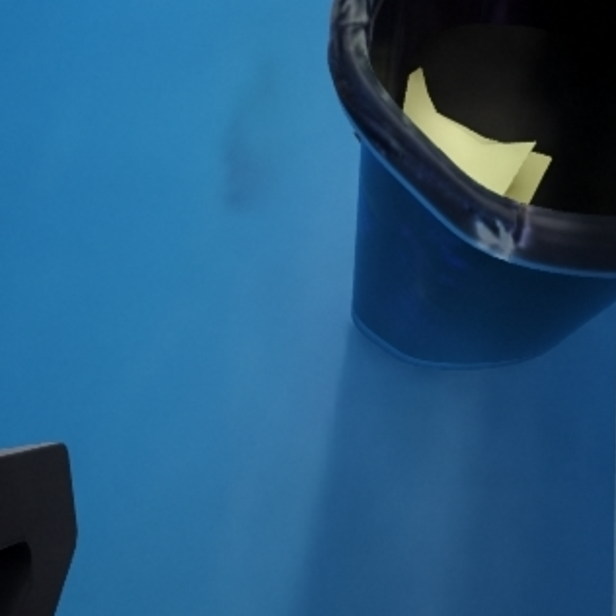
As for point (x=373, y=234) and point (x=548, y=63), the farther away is point (x=548, y=63).
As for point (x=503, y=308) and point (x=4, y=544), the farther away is point (x=503, y=308).
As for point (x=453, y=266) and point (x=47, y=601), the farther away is point (x=453, y=266).
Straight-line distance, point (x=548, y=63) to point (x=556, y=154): 6.1 in.
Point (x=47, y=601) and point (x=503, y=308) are 26.7 in apart.
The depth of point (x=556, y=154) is 38.1 in.
